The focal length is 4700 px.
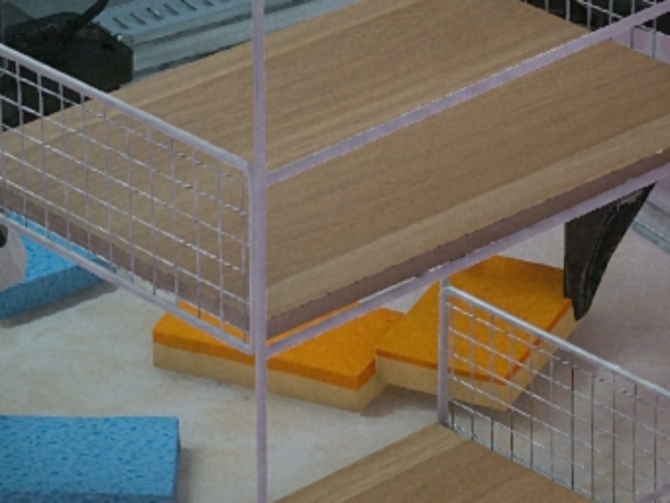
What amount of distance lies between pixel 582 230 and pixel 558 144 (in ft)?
1.08

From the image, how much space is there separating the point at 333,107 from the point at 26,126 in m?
0.13

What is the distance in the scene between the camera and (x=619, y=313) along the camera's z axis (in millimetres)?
2318

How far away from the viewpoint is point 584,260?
226.0 centimetres

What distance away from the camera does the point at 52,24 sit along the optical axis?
8.246ft

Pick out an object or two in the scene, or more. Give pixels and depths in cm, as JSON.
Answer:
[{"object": "blue cleaning sponge", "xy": [81, 450], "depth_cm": 217.0}]

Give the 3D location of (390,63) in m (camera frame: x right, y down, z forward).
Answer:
(0.023, -0.079, 1.989)

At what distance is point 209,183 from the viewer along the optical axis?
188.3 cm

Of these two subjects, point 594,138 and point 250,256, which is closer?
point 250,256

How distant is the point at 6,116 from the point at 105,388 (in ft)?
0.89

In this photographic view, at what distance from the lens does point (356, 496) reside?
6.997ft

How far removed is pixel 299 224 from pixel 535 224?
0.10 m

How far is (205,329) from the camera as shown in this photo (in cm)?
180.0

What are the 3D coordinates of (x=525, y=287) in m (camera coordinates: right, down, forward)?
(0.093, 0.018, 2.287)

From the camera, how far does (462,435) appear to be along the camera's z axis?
86.34 inches

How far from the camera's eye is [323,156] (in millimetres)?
1762
